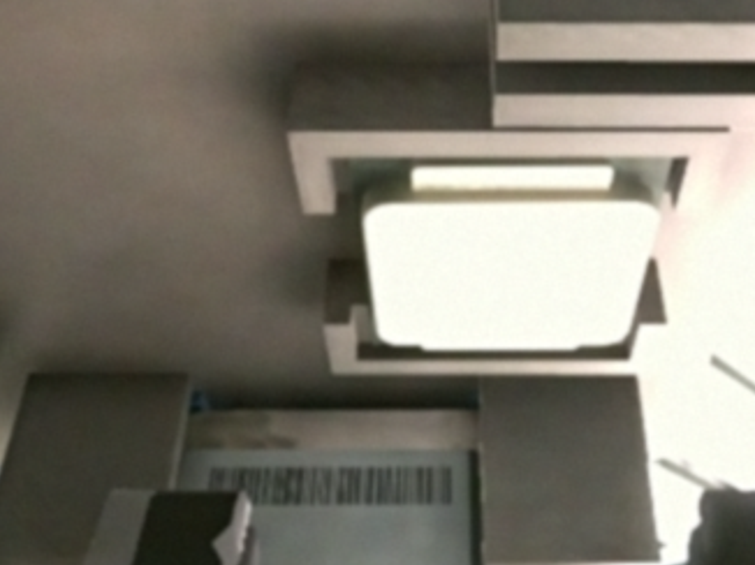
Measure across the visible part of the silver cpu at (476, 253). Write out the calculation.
Physical size ~ 4.3 cm
Opposite edges: (361, 253), (648, 253)
Size in pixels = 648 - 361 = 287 px
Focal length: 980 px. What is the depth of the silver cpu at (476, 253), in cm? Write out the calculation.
Depth = focal length * physical size / size in pixels = 980 * 4.3 / 287 = 14.7 cm
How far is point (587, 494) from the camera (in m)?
0.190
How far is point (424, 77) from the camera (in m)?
0.134
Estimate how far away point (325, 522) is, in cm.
19.3
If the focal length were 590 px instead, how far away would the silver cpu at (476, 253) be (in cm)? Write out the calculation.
Depth = focal length * physical size / size in pixels = 590 * 4.3 / 287 = 8.8 cm
